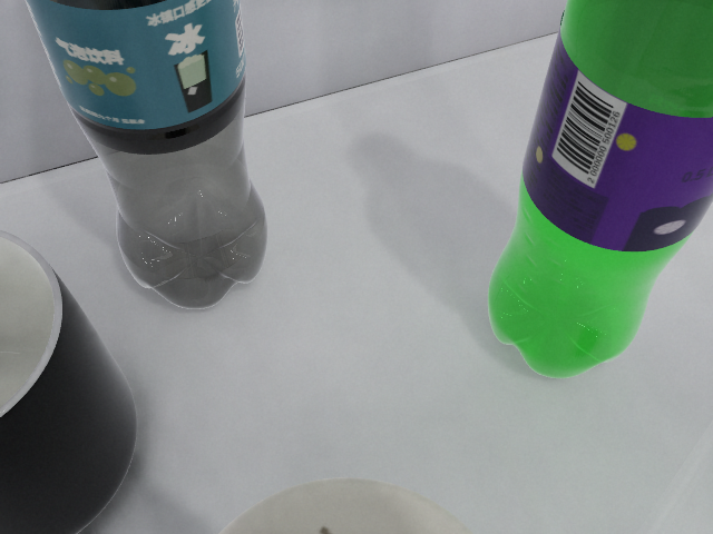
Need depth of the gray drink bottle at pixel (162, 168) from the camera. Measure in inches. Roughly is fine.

around 11 in

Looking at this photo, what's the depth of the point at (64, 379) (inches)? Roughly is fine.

around 10 in

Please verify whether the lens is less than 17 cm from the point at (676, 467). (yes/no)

no

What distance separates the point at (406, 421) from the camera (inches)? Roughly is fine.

around 13 in

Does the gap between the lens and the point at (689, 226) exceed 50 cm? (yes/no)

no

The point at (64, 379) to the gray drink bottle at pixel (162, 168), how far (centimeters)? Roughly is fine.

around 8 cm

